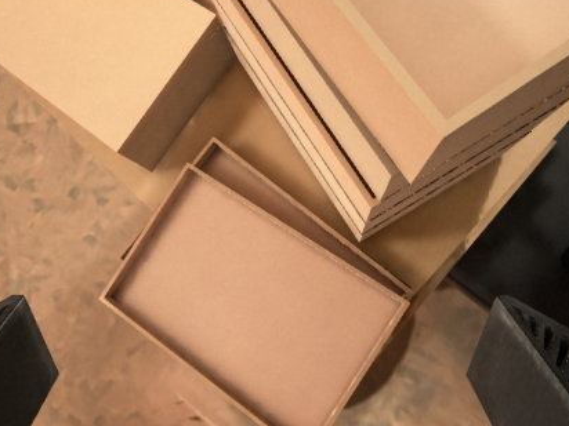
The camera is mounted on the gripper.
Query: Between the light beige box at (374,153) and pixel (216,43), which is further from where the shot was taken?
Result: pixel (216,43)
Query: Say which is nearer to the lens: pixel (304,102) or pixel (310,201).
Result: pixel (304,102)
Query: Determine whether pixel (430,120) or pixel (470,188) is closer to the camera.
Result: pixel (430,120)
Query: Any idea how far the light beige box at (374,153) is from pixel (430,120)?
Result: 3.4in
